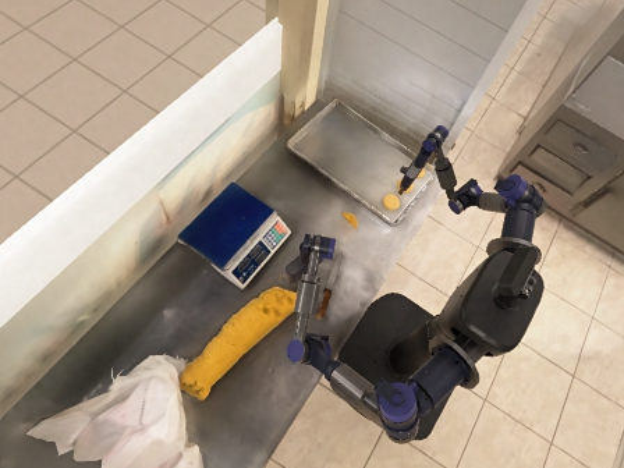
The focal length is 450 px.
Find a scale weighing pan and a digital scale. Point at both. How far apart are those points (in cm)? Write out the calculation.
Scale weighing pan: at (237, 208), depth ≈ 179.7 cm
Digital scale: at (251, 258), depth ≈ 177.0 cm
Difference across the image ≈ 21.0 cm
Depth difference = 179.7 - 177.0 = 2.7 cm
Straight-line distance = sqrt(difference across the image^2 + depth difference^2) = sqrt(21.0^2 + 2.7^2) = 21.2 cm
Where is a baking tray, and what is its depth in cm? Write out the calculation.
Position in the image: (350, 142)
Edges: (310, 119), (417, 198)
Size in pixels = sqrt((417 - 310)^2 + (198 - 119)^2) = 133 px
Real size ≈ 63.7 cm
Distance = focal length * real size / size in pixels = 450 * 63.7 / 133 = 215.5 cm
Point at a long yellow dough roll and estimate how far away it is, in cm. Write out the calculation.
Position in the image: (248, 326)
Edges: (185, 390), (286, 290)
Size in pixels = sqrt((286 - 185)^2 + (390 - 290)^2) = 142 px
Real size ≈ 49.5 cm
Distance = focal length * real size / size in pixels = 450 * 49.5 / 142 = 156.9 cm
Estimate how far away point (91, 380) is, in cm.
154.1
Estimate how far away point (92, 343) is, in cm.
159.2
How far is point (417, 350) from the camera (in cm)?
183.0
